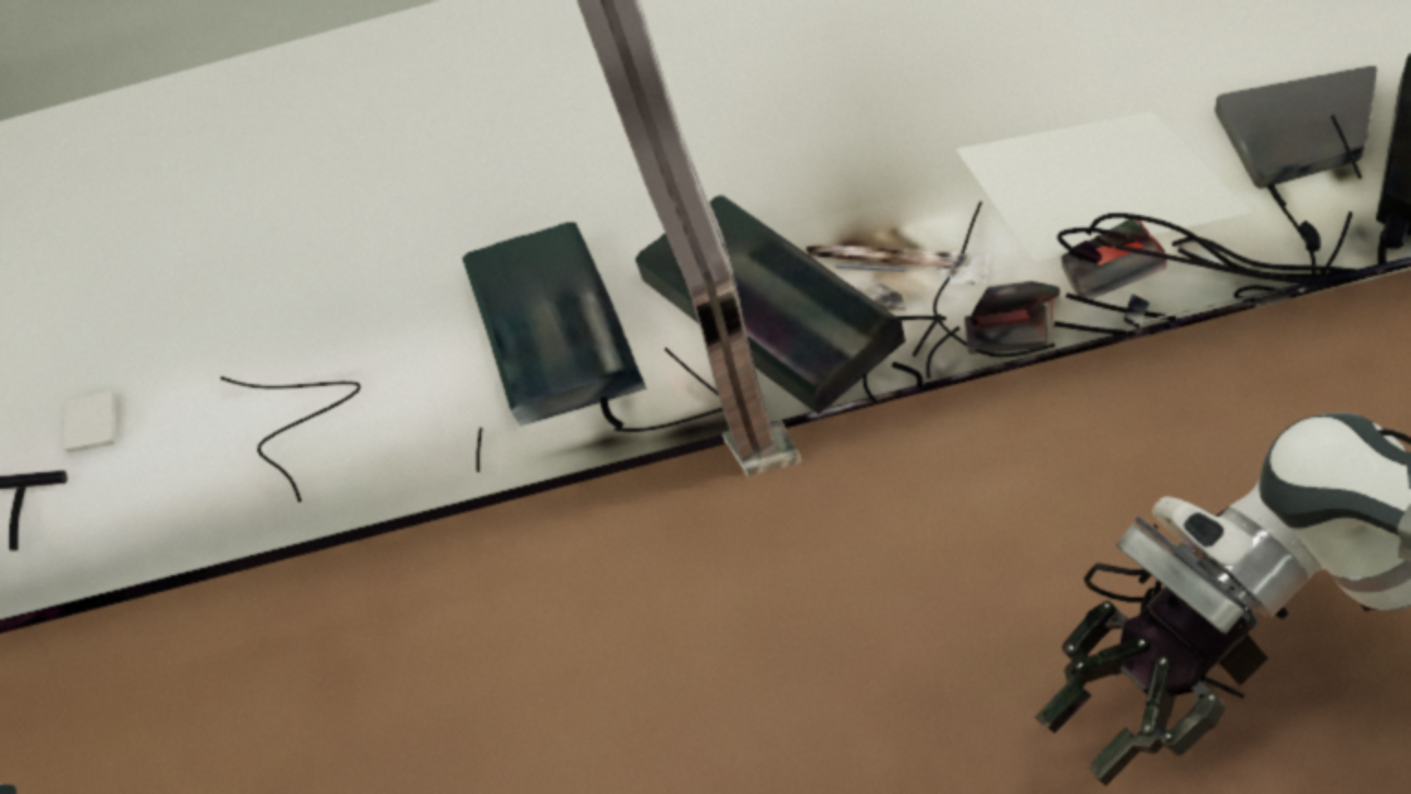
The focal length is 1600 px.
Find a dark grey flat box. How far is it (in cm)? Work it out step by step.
Pixel: (1270, 138)
Endpoints: (1231, 143), (1370, 116)
Size in pixels = sqrt((1370 - 1231)**2 + (143 - 116)**2) = 142 px
Physical size ~ 14.9 cm
Distance = focal length * physical size / size in pixels = 1600 * 14.9 / 142 = 167.9 cm
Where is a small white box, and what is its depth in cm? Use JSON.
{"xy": [92, 419], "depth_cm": 189.6}
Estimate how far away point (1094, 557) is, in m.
1.618
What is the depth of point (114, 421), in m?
1.900
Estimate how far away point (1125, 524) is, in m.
1.629
